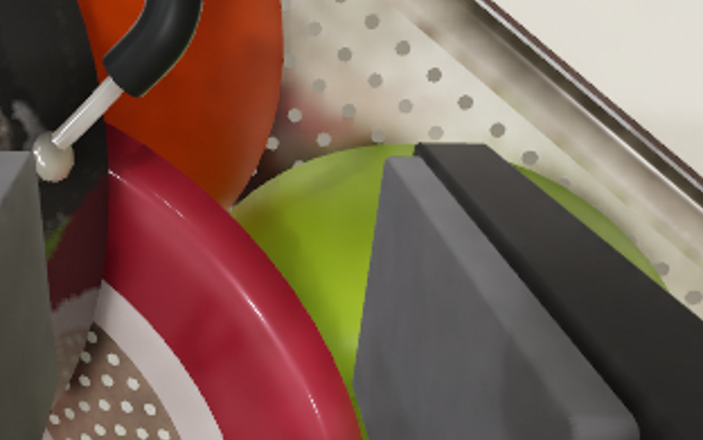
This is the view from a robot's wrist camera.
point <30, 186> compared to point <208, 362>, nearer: Point <30, 186>.
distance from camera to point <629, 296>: 4.4 centimeters.
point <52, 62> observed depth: 16.5 centimeters.
